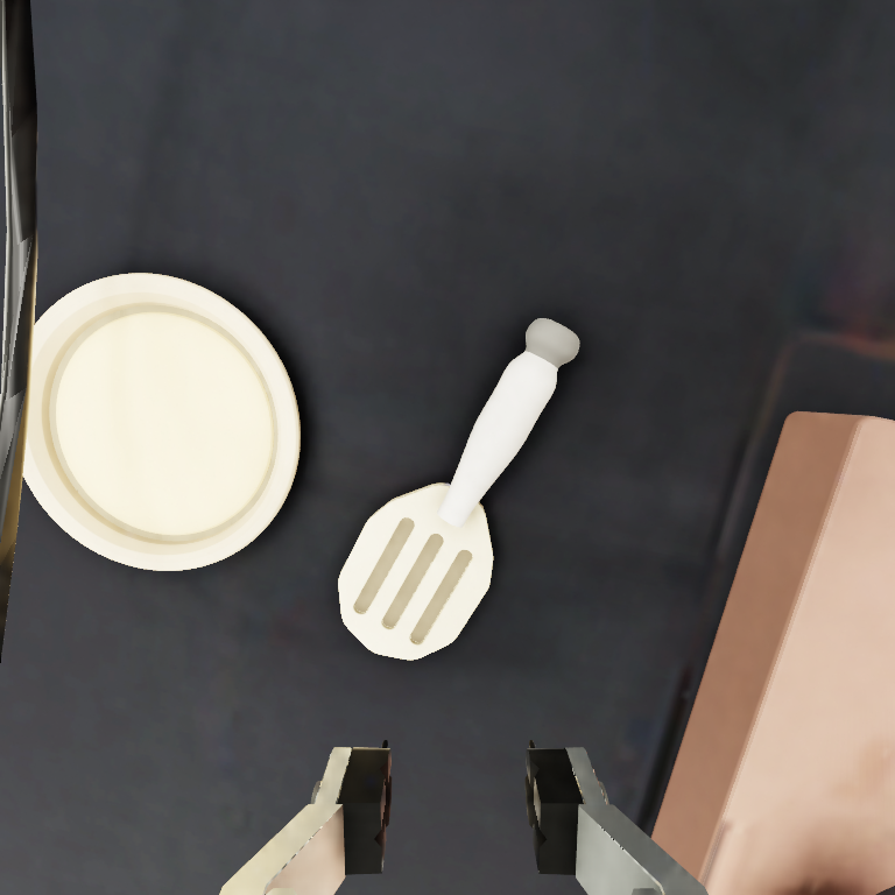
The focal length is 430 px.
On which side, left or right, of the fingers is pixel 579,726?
Right
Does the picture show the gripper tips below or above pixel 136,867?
Above
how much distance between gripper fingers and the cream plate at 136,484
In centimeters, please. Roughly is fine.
Approx. 18 cm
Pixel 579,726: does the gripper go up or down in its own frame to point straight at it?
Down
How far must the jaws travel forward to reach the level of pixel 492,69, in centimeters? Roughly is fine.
Approx. 9 cm
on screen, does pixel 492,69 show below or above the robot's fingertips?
Above
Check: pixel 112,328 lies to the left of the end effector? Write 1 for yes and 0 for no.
1
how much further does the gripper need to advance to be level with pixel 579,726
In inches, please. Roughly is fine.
Approx. 4 in
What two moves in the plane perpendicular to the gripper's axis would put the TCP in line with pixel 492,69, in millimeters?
15 mm to the right and 227 mm up
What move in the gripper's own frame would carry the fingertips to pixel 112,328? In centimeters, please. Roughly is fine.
15 cm to the left, 13 cm up and 9 cm forward
